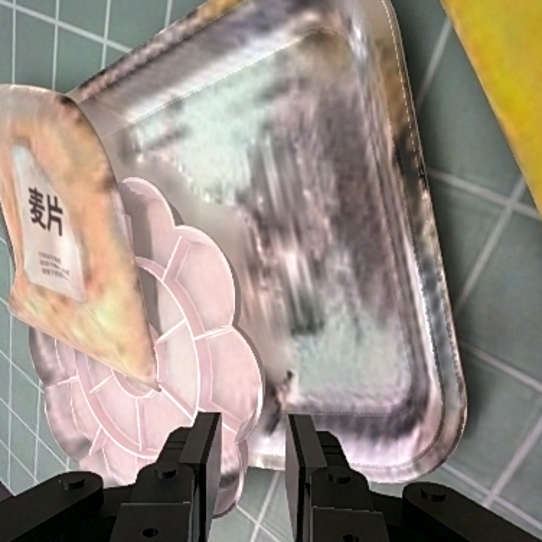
- Figure out the distance from the fingertips to pixel column 464, row 206.
- 99 mm
- What's the vertical misalignment between the gripper heading and pixel column 411, row 199, seen in the wrist cam?
- Up 72 mm
- I'm trying to aim at pixel column 59, row 268 — tell me the sideways and up/down shift.
- Left 95 mm; up 43 mm
